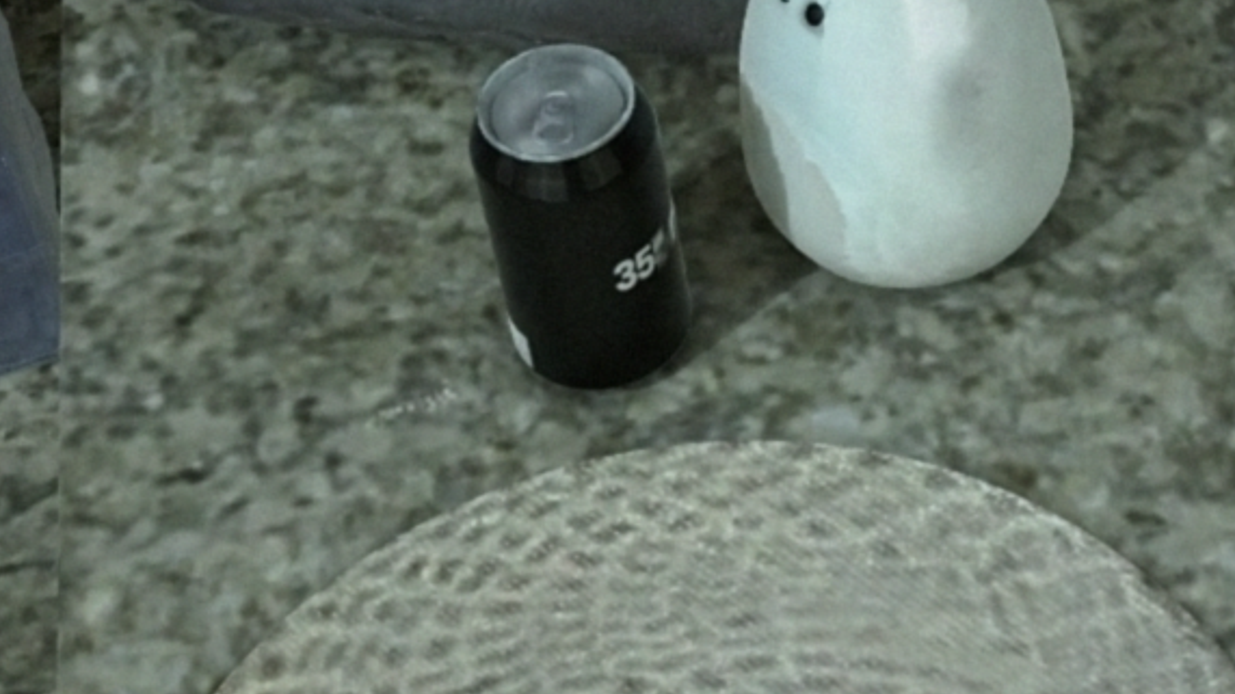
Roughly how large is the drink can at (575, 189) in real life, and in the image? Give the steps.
Actual span ≈ 12.7 cm
Endpoints: (541, 47), (622, 385)
Span in the image = √((622 - 541)² + (385 - 47)²) = 348 px
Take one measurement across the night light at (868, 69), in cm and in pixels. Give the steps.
Actual span ≈ 13.1 cm
Endpoints: (748, 6), (1065, 172)
Span in the image = √((1065 - 748)² + (172 - 6)²) = 358 px
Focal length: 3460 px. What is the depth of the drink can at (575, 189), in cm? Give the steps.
Depth = focal length × actual span / span in the image = 3460 × 12.7 / 348 = 126.3 cm
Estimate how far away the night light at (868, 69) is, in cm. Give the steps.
Depth = focal length × actual span / span in the image = 3460 × 13.1 / 358 = 126.6 cm
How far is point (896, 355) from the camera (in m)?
1.243
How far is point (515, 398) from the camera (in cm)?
124.9
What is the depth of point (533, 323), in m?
1.222
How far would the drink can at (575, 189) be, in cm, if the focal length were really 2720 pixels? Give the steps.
Depth = focal length × actual span / span in the image = 2720 × 12.7 / 348 = 99.3 cm
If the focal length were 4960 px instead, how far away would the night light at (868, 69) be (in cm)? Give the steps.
Depth = focal length × actual span / span in the image = 4960 × 13.1 / 358 = 181.5 cm
